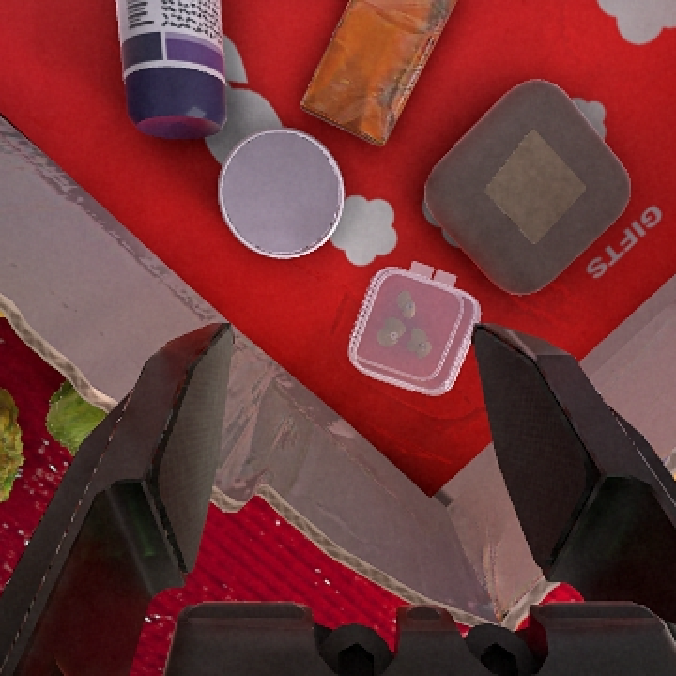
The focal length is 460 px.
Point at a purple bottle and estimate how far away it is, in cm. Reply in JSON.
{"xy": [169, 55], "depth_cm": 11.7}
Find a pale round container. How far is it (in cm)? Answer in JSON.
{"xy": [301, 211], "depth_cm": 13.8}
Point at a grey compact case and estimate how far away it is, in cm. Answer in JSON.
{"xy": [530, 216], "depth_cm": 13.5}
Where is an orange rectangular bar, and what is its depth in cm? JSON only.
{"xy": [376, 70], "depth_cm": 13.9}
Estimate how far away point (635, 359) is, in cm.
16.0
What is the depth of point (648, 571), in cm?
5.9
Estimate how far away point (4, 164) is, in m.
0.132
